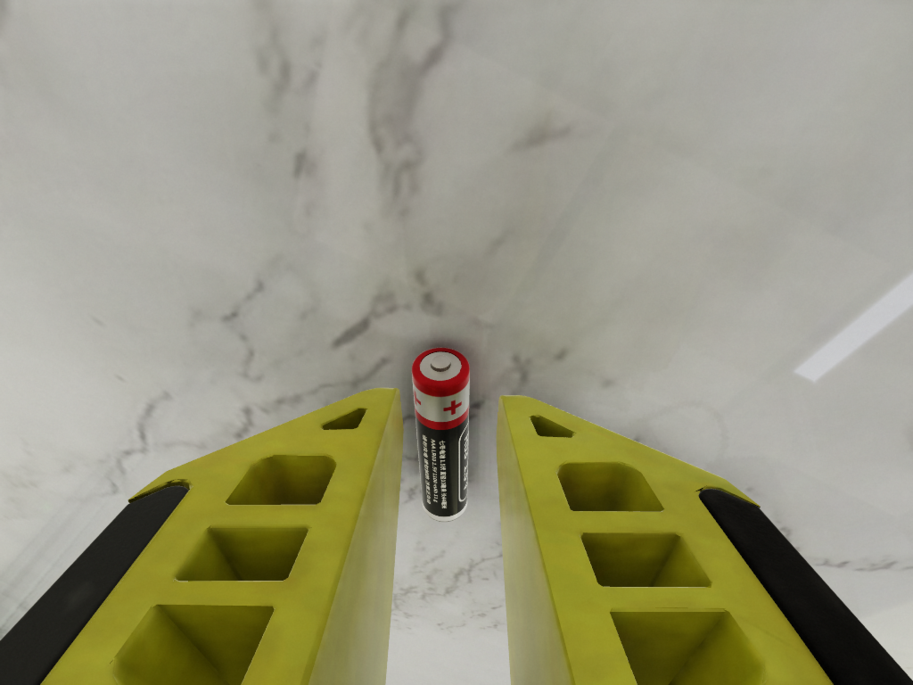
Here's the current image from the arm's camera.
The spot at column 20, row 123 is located 86 mm from the end effector's fingertips.
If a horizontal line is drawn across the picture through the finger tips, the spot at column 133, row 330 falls above it.
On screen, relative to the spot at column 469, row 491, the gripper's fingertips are higher.
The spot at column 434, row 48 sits 54 mm from the gripper's fingertips.
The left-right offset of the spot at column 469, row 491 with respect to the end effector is 4 mm to the right.
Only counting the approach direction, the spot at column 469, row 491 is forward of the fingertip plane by 8 mm.
